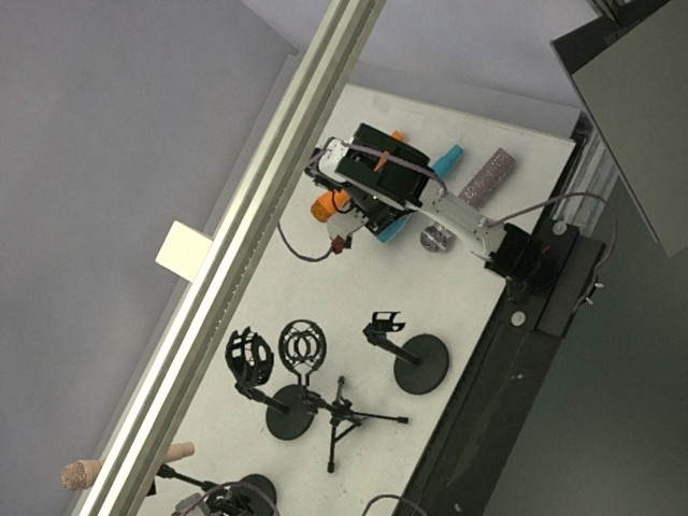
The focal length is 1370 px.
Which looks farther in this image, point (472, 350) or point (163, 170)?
point (163, 170)

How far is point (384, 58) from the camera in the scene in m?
2.77

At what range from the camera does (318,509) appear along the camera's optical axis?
2.50 m

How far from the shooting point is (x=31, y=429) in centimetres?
271.8

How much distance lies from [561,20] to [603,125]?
0.988 ft

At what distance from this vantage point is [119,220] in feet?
9.02

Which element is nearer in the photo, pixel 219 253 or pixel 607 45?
pixel 219 253

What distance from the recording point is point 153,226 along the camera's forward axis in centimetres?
281.8

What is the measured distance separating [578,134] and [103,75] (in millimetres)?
905

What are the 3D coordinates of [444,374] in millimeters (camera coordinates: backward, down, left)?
(-2446, 207, -179)

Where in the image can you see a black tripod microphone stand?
[313, 398]

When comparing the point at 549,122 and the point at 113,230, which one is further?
the point at 113,230

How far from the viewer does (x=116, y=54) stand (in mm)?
2638

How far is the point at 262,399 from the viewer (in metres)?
2.52

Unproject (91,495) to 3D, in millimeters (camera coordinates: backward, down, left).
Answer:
(-1445, 249, 265)

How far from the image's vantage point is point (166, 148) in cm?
279.1

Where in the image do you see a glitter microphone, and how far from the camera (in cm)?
(486,177), 251.7 cm

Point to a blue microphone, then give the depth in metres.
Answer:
[443, 170], 2.589 metres

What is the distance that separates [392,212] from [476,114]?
0.28m

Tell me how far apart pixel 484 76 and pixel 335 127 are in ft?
1.22
